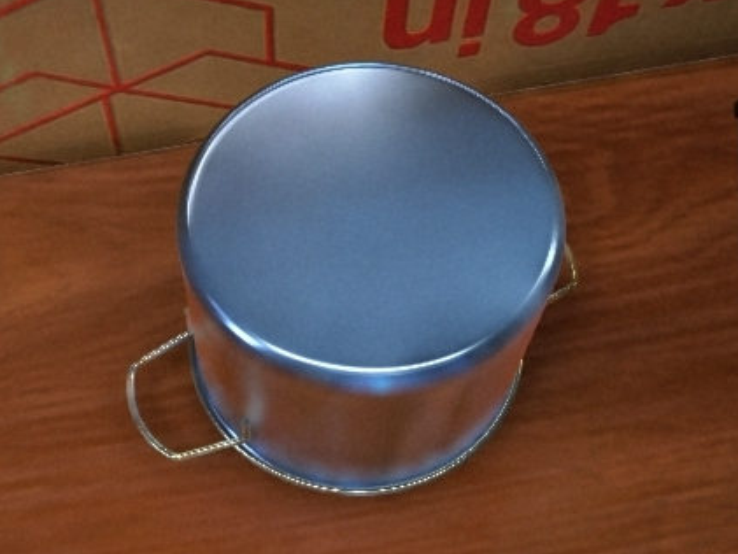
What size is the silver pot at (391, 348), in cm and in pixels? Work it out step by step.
Actual size ~ 11.2 cm
Opposite edges: (306, 488), (426, 70)
Apparent size = sqrt((426 - 306)**2 + (488 - 70)**2) = 435 px
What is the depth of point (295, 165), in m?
0.227
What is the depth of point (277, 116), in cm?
23.3
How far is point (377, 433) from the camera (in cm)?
23.0
